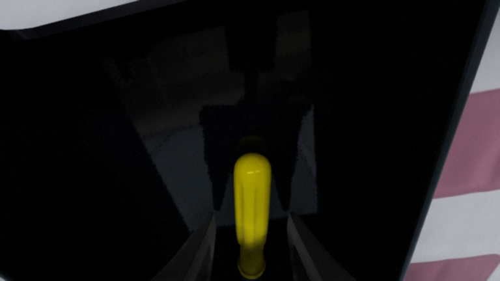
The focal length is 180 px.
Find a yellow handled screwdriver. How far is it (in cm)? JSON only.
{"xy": [247, 222], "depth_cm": 8.7}
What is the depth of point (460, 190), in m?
0.11
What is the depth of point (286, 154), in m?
0.09
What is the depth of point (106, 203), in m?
0.10
